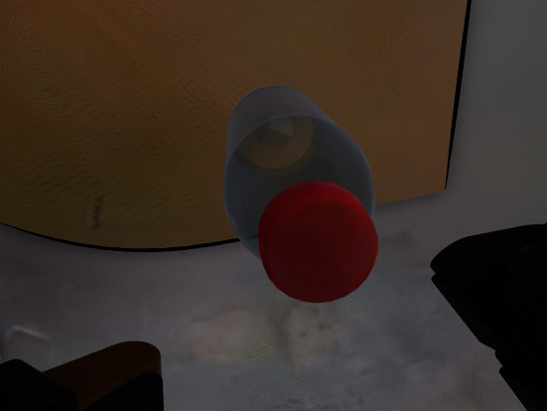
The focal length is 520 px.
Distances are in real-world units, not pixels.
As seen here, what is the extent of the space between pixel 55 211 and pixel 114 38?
0.14m

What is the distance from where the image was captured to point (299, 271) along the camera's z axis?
0.17 metres

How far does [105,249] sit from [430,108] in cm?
26.8

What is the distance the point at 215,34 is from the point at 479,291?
11.54 inches

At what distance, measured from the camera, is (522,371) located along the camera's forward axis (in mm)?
125

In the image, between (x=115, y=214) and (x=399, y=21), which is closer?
(x=399, y=21)

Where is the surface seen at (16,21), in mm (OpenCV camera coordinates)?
(-173, -124, 345)

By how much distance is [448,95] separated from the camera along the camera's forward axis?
381mm

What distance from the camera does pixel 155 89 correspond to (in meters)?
0.36

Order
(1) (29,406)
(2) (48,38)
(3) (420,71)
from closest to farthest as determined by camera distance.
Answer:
1. (1) (29,406)
2. (2) (48,38)
3. (3) (420,71)

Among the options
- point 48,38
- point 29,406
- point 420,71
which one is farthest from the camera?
point 420,71

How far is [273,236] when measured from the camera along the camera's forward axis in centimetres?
16.4

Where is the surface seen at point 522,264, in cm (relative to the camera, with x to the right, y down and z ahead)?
(4.5, 1.1, 9.6)

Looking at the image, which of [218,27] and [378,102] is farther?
[378,102]

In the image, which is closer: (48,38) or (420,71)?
(48,38)

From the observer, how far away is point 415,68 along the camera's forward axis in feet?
1.23

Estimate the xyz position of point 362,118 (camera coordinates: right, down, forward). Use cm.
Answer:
(6.5, -6.3, 38.2)

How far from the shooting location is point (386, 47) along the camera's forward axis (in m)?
0.37

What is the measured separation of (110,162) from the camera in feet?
1.24

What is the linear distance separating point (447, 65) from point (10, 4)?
30.1 cm

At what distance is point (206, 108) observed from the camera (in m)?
0.37

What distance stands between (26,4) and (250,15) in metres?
0.15

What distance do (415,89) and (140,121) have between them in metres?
0.20
